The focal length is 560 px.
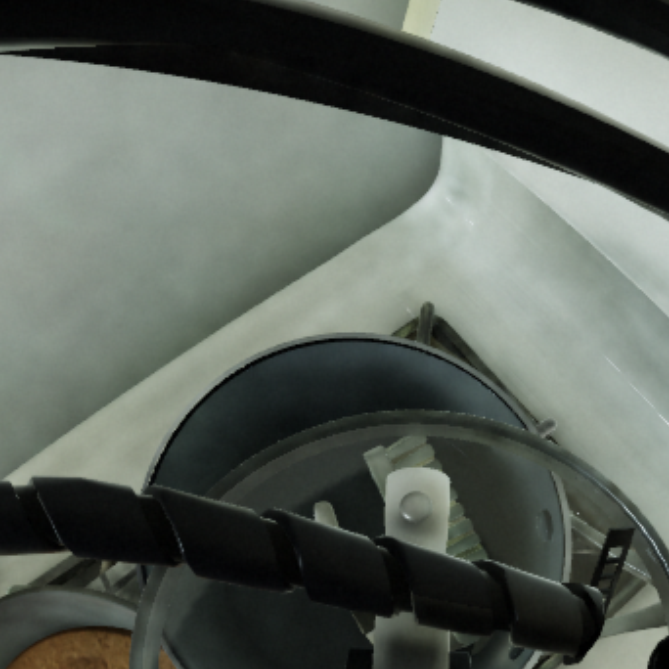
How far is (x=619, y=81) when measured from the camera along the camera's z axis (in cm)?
18.0

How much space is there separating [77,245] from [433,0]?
0.749ft

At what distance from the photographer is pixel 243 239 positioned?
1.223 feet

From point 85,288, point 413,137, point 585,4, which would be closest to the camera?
point 585,4

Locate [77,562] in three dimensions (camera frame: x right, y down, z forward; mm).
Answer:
(-169, 144, 317)

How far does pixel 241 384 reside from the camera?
9.34 inches

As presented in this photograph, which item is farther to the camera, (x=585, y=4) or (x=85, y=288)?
(x=85, y=288)

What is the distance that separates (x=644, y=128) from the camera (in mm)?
180

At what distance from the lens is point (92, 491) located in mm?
65

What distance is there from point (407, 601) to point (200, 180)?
287 mm

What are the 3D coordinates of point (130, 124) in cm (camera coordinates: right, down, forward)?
(-10.5, -10.4, 25.7)

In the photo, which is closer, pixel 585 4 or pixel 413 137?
pixel 585 4

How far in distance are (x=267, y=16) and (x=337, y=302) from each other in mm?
351

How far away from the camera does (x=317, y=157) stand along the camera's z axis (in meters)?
0.354

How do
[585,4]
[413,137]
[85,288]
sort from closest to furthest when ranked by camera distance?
[585,4] < [85,288] < [413,137]

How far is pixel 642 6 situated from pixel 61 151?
0.910 feet

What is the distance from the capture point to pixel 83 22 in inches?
0.95

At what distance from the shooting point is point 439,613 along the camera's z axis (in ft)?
0.224

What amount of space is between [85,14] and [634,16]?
29 millimetres

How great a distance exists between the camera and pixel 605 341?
0.317 meters

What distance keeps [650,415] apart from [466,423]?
0.210 m

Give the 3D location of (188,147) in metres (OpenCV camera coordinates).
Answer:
(-0.082, -0.101, 0.290)
